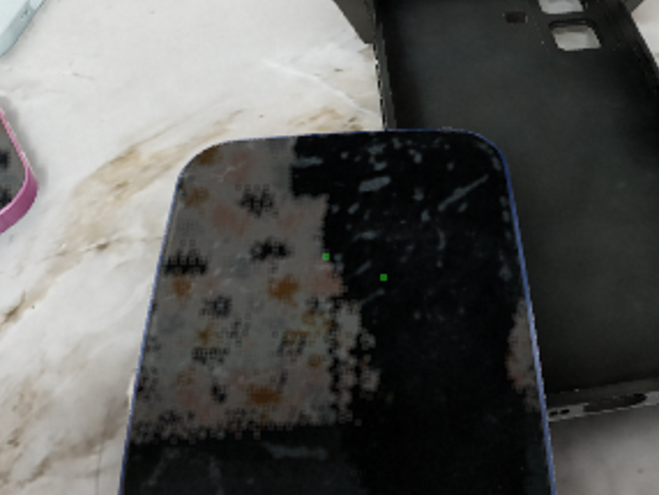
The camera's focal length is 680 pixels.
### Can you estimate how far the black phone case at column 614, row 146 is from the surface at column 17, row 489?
16.9 cm

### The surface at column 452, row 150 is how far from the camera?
14.4 cm

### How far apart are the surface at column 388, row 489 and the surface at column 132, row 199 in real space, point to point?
12.1 cm

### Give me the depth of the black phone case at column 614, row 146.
16.1 cm

